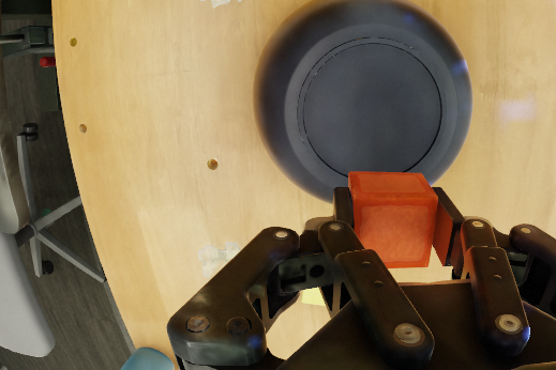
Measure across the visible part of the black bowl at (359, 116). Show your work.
Physical size ≈ 14.1 cm
Opposite edges: (254, 113), (469, 71)
Apparent size = √((469 − 254)² + (113 − 71)²) = 219 px
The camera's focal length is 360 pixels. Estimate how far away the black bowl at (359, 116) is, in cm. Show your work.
Depth = focal length × physical size ÷ apparent size = 360 × 14.1 ÷ 219 = 23.2 cm
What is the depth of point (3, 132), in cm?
24.8
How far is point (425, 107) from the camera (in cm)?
21.0
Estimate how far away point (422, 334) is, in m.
0.070
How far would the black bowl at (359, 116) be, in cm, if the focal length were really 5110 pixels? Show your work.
Depth = focal length × physical size ÷ apparent size = 5110 × 14.1 ÷ 219 = 329.0 cm
